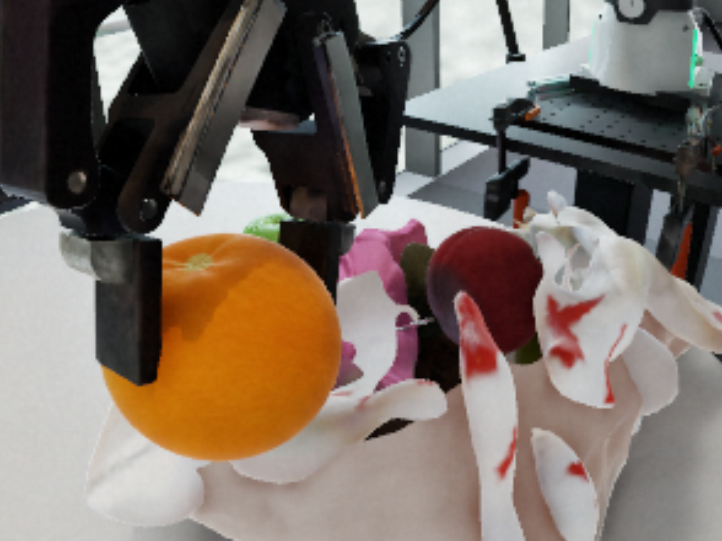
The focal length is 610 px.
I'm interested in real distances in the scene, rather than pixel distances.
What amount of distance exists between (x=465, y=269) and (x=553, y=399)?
0.275ft

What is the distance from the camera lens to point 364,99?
0.722 ft

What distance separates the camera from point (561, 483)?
0.265 m

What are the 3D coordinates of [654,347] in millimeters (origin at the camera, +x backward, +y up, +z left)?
(-316, -47, -165)

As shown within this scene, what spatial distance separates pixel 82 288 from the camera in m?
0.567

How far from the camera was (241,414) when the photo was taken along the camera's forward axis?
0.147 meters

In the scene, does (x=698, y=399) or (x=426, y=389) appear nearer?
(x=426, y=389)

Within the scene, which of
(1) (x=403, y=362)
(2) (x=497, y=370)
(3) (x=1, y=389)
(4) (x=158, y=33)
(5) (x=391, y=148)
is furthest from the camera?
(3) (x=1, y=389)

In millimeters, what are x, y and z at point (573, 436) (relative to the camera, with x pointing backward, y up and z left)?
(-289, -86, -107)

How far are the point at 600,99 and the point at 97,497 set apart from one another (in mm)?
749

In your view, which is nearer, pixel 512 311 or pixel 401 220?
pixel 512 311

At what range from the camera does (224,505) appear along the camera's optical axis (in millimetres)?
271

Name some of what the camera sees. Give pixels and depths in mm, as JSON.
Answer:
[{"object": "orange fruit", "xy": [268, 365], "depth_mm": 148}]

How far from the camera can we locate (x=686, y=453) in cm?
35.2

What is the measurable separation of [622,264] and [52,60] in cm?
29.3

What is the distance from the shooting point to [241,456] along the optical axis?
0.160 metres

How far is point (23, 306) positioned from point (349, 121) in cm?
50.3

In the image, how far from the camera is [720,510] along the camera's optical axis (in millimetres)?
308
